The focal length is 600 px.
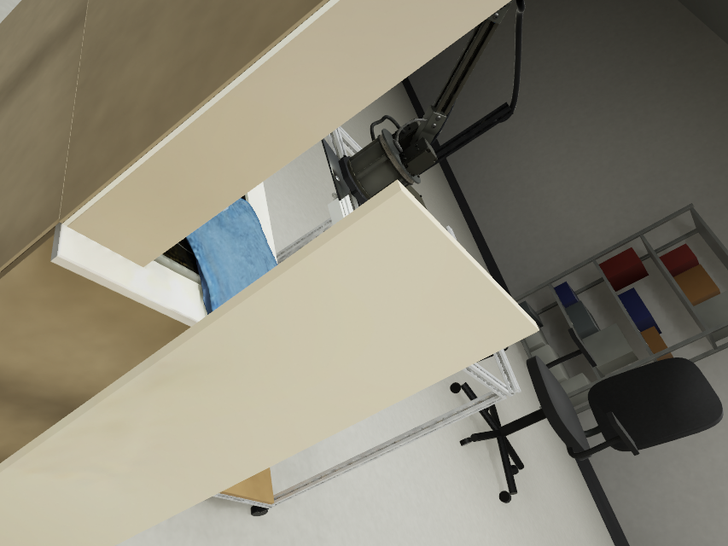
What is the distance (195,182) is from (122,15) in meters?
0.248

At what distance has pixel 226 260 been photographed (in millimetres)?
609

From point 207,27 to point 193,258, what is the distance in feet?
0.718

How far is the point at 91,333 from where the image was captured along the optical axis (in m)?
0.575

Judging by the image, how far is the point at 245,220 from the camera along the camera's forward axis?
0.684 metres

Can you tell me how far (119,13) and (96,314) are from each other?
0.300 m

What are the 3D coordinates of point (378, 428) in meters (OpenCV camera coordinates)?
(0.055, 0.595, 2.292)

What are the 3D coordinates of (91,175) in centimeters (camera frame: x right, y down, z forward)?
(-21.2, -7.6, 45.9)

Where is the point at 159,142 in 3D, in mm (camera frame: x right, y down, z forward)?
(-146, -93, 422)

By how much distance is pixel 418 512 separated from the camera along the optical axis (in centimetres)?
221.6

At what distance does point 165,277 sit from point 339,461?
153.1cm

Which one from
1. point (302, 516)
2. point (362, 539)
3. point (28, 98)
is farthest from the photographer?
point (362, 539)

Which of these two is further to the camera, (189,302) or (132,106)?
(189,302)

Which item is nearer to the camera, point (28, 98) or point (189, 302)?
point (189, 302)

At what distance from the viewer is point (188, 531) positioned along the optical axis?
1.280 metres

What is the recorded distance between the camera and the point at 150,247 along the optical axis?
498 mm

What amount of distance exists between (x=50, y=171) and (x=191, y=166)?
15.9 centimetres

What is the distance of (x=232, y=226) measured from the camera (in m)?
0.655

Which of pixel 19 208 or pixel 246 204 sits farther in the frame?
pixel 246 204

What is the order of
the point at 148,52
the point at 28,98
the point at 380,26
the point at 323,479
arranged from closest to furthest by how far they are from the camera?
the point at 380,26 → the point at 148,52 → the point at 28,98 → the point at 323,479

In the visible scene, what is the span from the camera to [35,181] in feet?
1.718

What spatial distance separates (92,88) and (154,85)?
117mm

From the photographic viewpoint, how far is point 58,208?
0.468m
